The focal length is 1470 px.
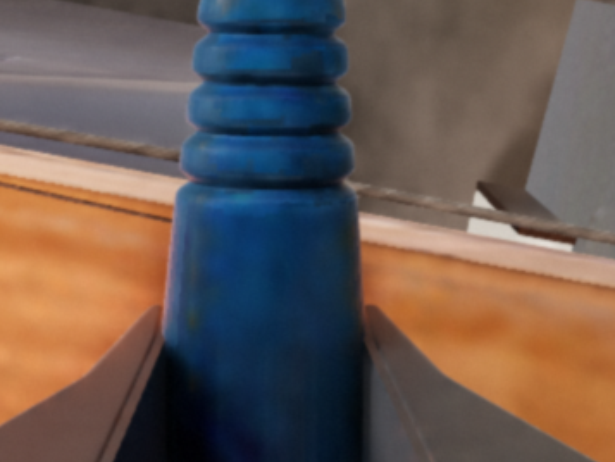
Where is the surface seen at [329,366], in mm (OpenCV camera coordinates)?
(2, 14, 157)

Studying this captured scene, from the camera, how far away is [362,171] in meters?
0.920

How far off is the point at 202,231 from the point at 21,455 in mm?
39

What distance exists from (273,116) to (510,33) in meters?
0.771

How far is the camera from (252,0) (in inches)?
6.15

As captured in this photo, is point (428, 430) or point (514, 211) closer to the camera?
point (428, 430)

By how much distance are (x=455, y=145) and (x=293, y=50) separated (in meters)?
0.769

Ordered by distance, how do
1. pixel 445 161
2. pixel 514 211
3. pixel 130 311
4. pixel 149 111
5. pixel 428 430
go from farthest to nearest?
pixel 445 161 → pixel 514 211 → pixel 149 111 → pixel 130 311 → pixel 428 430

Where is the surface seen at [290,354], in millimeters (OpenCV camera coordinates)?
(-2, 13, 155)

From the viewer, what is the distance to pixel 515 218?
0.678 ft

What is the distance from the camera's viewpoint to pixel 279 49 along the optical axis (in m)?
0.155

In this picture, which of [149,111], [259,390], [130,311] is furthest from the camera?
[149,111]

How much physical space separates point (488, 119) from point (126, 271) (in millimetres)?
753

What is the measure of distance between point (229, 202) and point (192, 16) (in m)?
0.762

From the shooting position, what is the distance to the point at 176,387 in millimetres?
160

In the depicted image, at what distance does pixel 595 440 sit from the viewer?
18.3cm

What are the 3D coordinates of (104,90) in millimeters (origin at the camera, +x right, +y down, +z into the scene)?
(-50, -34, 357)

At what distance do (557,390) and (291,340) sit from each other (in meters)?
0.042

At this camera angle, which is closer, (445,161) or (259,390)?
(259,390)

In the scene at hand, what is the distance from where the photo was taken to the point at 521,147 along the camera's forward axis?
0.919 meters

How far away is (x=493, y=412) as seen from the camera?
137 millimetres

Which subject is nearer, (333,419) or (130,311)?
(333,419)

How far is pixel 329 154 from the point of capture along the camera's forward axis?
157mm
